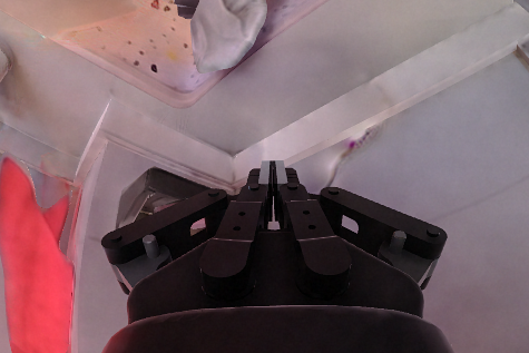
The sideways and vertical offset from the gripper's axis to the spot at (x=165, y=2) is 13.6cm to the left and 16.3cm up.
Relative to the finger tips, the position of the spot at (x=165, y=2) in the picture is higher.
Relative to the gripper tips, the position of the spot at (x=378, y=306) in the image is lower.
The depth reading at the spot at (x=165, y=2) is 26.9cm.
